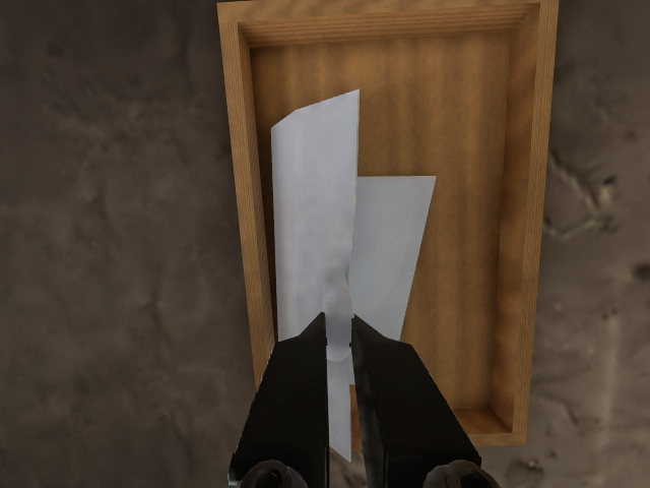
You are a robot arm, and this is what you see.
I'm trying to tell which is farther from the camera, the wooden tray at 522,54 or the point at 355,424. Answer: point at 355,424
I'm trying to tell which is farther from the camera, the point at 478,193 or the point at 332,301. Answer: point at 478,193
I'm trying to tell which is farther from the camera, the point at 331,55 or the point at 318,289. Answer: point at 331,55
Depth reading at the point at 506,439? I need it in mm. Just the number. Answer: 132
